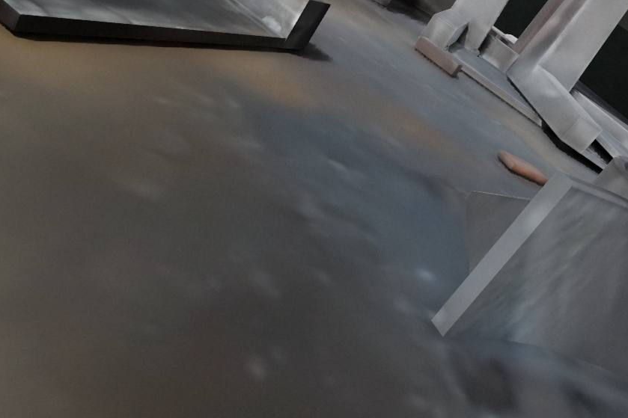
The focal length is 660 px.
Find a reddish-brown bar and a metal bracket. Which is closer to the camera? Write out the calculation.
Reddish-brown bar: at (429, 52), depth ≈ 34.5 cm
Metal bracket: at (587, 7), depth ≈ 40.0 cm
Comparison: 34.5 < 40.0
Answer: reddish-brown bar
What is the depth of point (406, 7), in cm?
49.5
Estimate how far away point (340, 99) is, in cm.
19.1
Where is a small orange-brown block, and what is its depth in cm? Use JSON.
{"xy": [522, 166], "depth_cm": 24.4}
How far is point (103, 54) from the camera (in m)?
0.12
